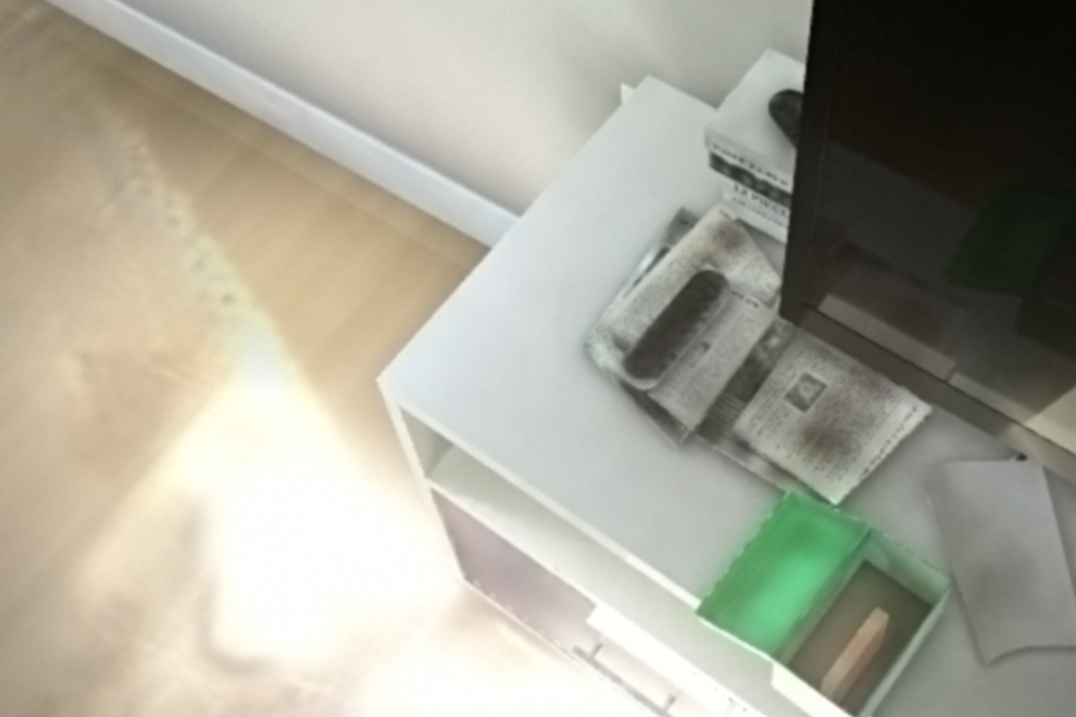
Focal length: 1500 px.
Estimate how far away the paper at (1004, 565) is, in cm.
121.7
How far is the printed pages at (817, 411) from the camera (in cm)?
132.0
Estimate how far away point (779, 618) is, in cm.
121.3
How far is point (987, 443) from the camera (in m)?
1.33
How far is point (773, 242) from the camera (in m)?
1.48
